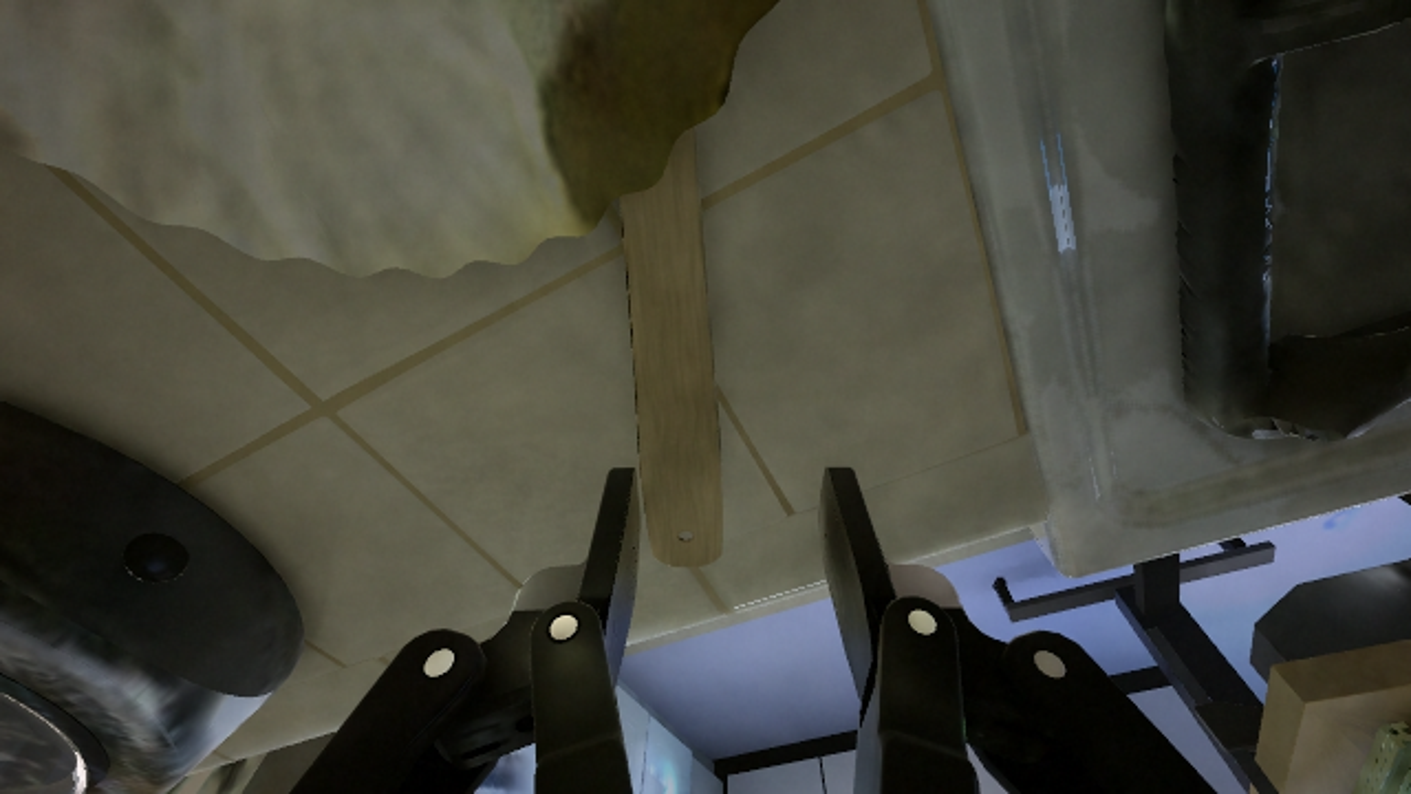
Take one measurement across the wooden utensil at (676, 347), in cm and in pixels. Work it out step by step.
Physical size ≈ 2.2 cm
Edges: (633, 351), (711, 345)
Size in pixels = √((711 − 633)² + (351 − 345)²) = 78 px
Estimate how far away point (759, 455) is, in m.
0.173
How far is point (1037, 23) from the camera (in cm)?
11.3
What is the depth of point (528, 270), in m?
0.139
